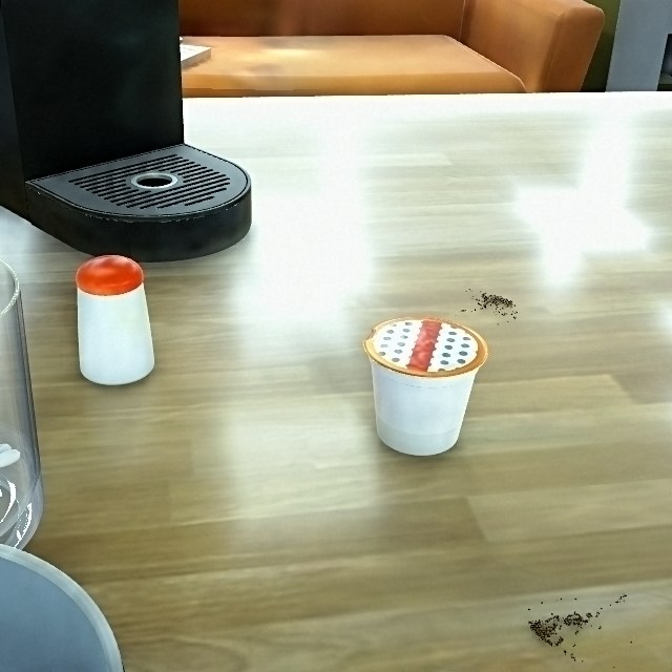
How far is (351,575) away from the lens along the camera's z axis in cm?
33.4

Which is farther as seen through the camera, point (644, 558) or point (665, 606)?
point (644, 558)

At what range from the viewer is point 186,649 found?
303mm

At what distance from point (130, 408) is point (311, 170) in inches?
13.02

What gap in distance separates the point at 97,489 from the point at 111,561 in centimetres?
4.2

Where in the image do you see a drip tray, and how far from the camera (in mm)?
(211, 190), 578 mm

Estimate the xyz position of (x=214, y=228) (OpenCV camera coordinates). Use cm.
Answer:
(-7.1, -6.3, 55.7)

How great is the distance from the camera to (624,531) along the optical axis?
1.180 feet

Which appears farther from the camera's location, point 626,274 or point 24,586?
point 626,274

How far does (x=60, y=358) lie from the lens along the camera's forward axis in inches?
17.97

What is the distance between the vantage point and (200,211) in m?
0.547

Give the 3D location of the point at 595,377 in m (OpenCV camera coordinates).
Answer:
(0.125, 0.020, 0.458)

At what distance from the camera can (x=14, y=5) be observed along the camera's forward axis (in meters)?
0.536

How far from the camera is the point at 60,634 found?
25.2 centimetres

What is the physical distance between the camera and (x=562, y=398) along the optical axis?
17.35 inches

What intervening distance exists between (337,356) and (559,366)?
0.108m

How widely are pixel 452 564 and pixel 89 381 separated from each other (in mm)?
193

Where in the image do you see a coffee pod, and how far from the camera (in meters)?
[419,417], 0.384 meters

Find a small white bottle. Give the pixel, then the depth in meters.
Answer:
[105,330], 0.422 meters

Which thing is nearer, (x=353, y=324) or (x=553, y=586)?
(x=553, y=586)
